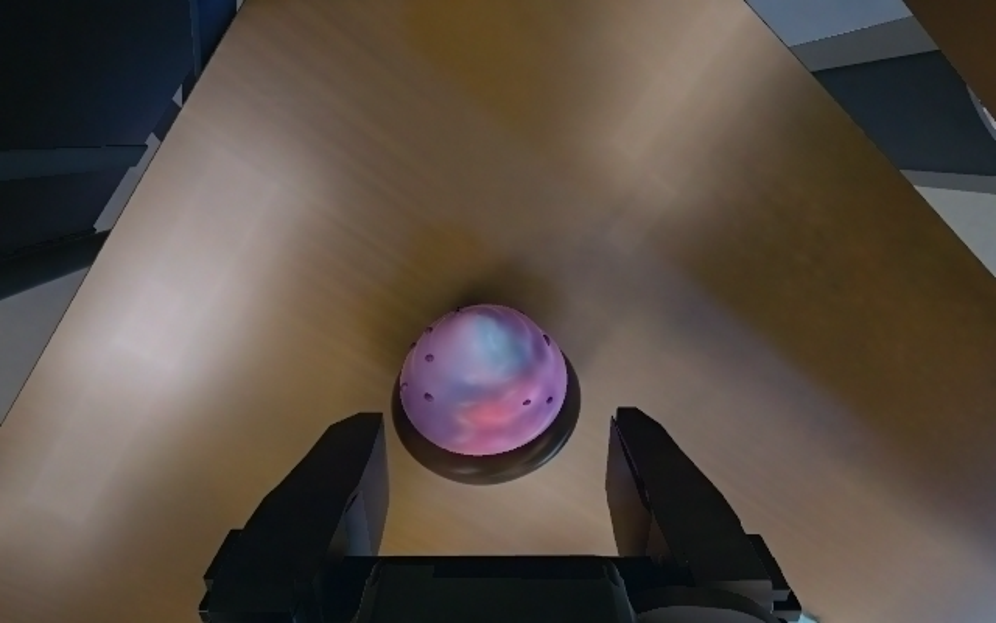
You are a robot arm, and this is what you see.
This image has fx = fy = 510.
1. is pixel (649, 192) left of the jaws
Yes or no?
No
2. Is the gripper's aim off pixel (175, 172) by no more than 50 millimetres? Yes or no?
No
3. Lining up with pixel (733, 175) — what's the left/right and up/down move for the gripper?
Right by 70 millimetres / up by 55 millimetres
